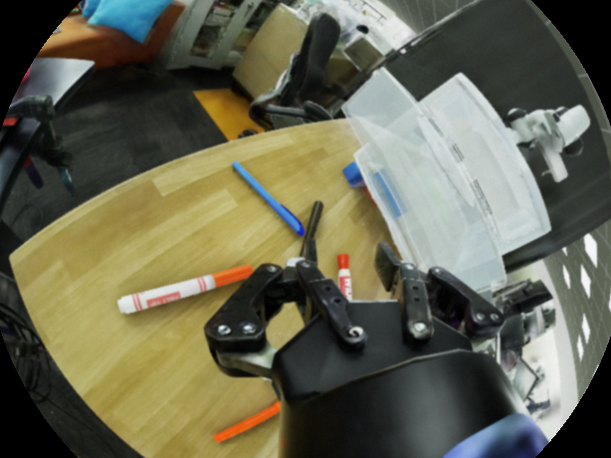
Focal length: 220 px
The distance from the camera to the blue marker at (254, 185) minus the distance to the orange marker at (255, 418) comes out to 5.0 in.
In camera coordinates, the spot at pixel (325, 178) has a depth of 15.8 in.
The camera's distance to the spot at pixel (229, 367) comes out to 2.9 in.
Of the two, the spot at pixel (406, 47) and the spot at pixel (194, 212), the farther is the spot at pixel (406, 47).
The spot at pixel (449, 336) is at a depth of 2.8 in.
From the viewpoint of this photo, the spot at pixel (324, 367) is 2.5 in away.
The picture puts the spot at pixel (509, 250) at a depth of 9.0 in.
